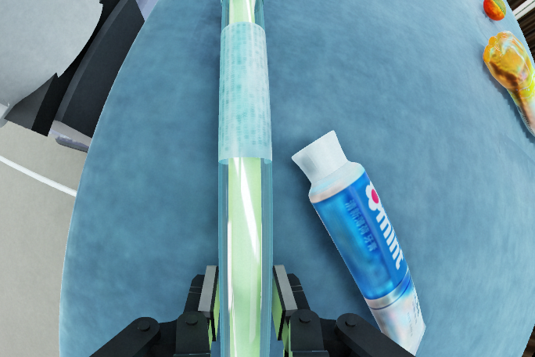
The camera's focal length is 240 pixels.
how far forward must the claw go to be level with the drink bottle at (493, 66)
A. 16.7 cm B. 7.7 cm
B. 7.7 cm
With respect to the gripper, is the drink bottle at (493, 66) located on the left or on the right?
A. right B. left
A. right
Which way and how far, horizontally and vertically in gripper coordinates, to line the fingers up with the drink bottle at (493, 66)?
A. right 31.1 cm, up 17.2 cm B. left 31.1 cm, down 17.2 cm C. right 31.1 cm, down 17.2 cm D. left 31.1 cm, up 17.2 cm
A. right 31.1 cm, up 17.2 cm
